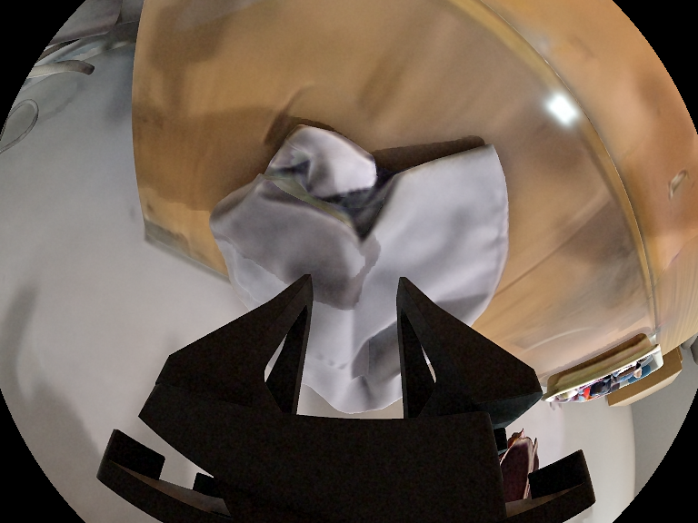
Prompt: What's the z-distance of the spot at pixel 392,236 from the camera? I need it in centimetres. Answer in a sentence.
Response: The spot at pixel 392,236 sits about 12.5 cm away.

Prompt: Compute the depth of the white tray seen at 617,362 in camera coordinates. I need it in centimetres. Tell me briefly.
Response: Looks like 23.5 cm.

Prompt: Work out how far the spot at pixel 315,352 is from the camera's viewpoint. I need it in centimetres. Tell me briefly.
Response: 14.9 cm.

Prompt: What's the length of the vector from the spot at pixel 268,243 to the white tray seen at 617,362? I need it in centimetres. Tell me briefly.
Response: About 54.0 cm apart.

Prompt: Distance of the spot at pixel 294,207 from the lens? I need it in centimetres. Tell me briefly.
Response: Roughly 10.9 cm.

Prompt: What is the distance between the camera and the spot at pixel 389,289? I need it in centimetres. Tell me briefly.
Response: Maybe 14.3 cm.

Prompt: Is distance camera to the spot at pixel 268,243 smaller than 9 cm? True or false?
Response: False

